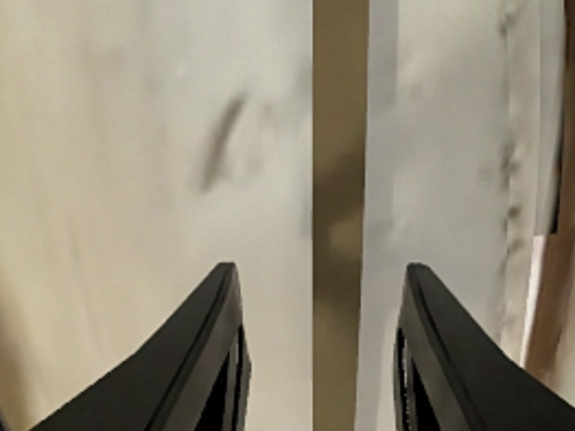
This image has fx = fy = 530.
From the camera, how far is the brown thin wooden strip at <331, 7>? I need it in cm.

9.5 centimetres

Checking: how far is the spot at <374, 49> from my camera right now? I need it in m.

0.107 metres

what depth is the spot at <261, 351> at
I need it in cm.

13.7 centimetres

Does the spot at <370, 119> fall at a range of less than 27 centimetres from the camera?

Yes

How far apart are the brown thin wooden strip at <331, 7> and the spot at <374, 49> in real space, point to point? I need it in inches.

0.6 inches

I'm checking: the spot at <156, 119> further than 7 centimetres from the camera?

Yes

